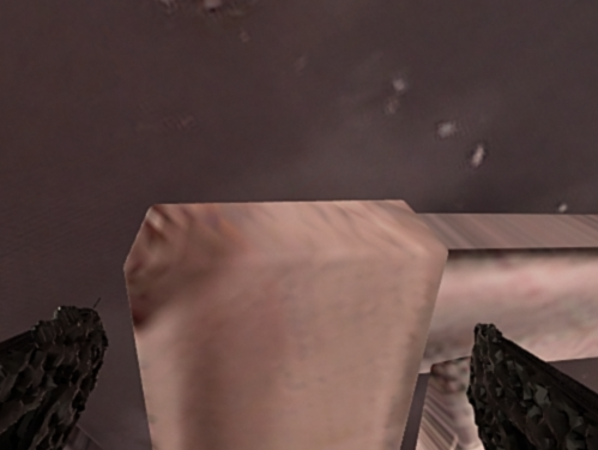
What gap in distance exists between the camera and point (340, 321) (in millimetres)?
82

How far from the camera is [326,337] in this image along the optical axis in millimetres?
84

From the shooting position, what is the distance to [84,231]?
127mm

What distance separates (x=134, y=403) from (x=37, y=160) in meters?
0.100

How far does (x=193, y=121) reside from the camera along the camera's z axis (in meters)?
0.117

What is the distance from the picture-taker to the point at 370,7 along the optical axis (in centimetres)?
10.9

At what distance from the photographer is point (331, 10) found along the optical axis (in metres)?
0.108

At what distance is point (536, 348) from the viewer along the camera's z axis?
13.7 cm

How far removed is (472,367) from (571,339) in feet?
0.234

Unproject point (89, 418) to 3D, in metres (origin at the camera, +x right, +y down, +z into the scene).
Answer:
(-0.079, 0.073, 0.161)

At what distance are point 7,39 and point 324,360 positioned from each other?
11.4 centimetres

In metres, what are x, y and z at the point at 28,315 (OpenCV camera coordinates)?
(-0.089, 0.029, 0.137)

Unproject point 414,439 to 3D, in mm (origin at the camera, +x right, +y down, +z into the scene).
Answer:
(60, 106, 199)

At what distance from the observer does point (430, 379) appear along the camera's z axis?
130 millimetres

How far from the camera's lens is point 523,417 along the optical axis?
0.074 m
